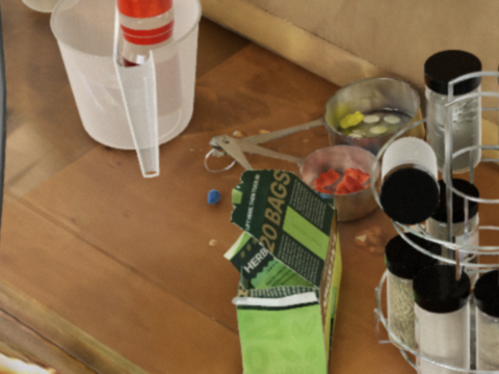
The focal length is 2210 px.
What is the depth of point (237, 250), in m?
1.797
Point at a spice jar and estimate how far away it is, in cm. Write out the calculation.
Pixel: (451, 296)
Edge pixels: (415, 316), (469, 316)
Size in the image = 469 − 415 = 54 px
Physical size ≈ 4.2 cm
Depth = focal length × physical size ÷ size in the image = 2210 × 4.2 ÷ 54 = 171.9 cm
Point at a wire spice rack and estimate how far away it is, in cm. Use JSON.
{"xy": [449, 123], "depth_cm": 168.3}
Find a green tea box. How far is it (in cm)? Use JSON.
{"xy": [286, 337], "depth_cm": 175.5}
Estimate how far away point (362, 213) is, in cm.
193.2
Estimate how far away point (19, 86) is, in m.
2.126
